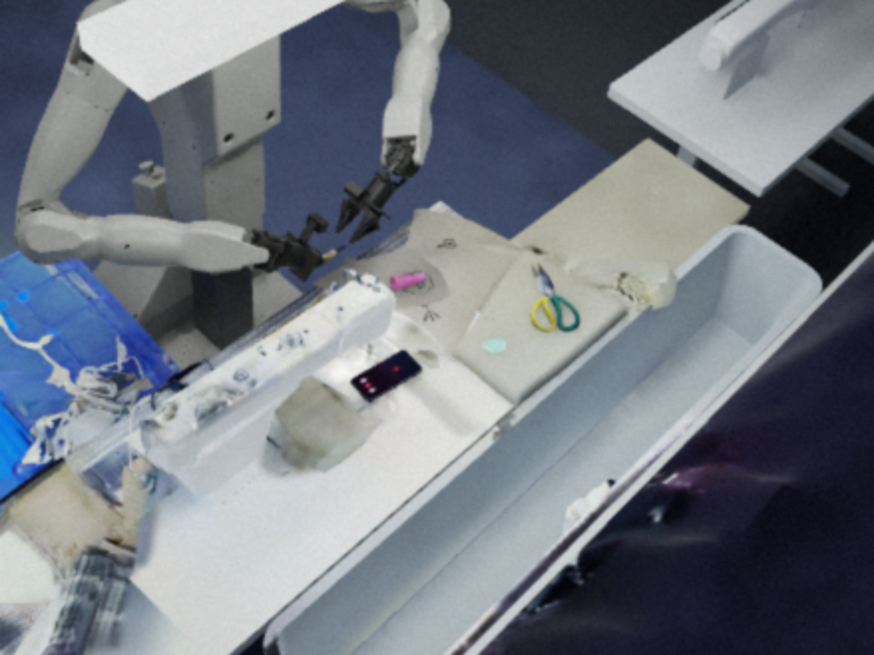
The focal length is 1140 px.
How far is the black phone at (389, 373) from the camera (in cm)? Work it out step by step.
Real size ≈ 15.6 cm
Edges: (357, 392), (414, 359)
Size in the image = √((414 - 357)² + (392 - 359)²) = 66 px
Distance from the camera = focal length · real size / size in the image = 1140 · 15.6 / 66 = 269.5 cm
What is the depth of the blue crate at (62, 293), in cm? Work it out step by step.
Real size ≈ 23.0 cm
Edges: (44, 352), (109, 292)
Size in the image = √((109 - 44)² + (352 - 292)²) = 88 px
Distance from the camera = focal length · real size / size in the image = 1140 · 23.0 / 88 = 298.0 cm
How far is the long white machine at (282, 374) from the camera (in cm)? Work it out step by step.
Real size ≈ 60.5 cm
Edges: (161, 466), (393, 292)
Size in the image = √((393 - 161)² + (466 - 292)²) = 290 px
Distance from the camera = focal length · real size / size in the image = 1140 · 60.5 / 290 = 237.8 cm
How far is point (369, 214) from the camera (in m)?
2.56
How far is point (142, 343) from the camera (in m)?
2.85
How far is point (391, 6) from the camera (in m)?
2.74
